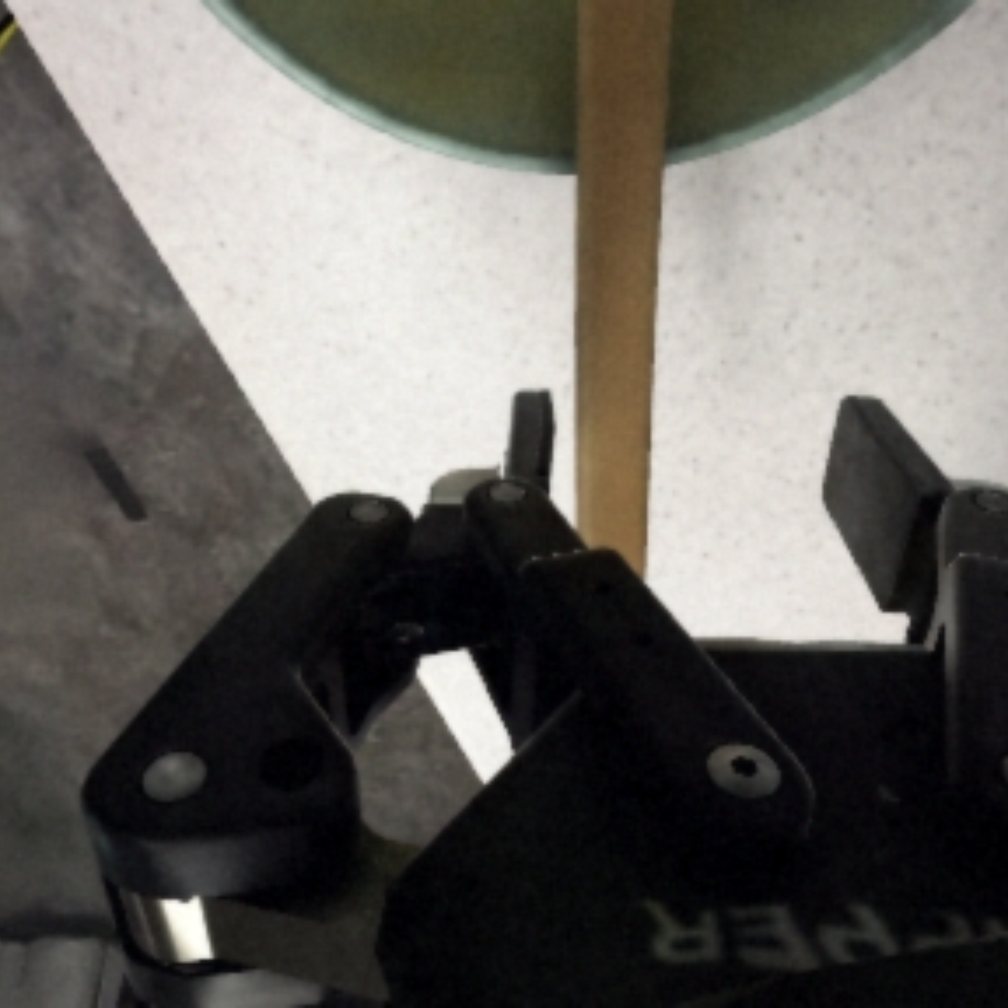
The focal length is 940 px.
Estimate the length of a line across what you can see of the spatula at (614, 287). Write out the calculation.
Actual span ≈ 1.6 cm
Opposite edges: (574, 287), (657, 288)
Apparent span = √((657 - 574)² + (288 - 287)²) = 83 px
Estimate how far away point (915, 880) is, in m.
0.077
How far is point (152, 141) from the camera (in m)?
0.265
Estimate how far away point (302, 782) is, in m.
0.089
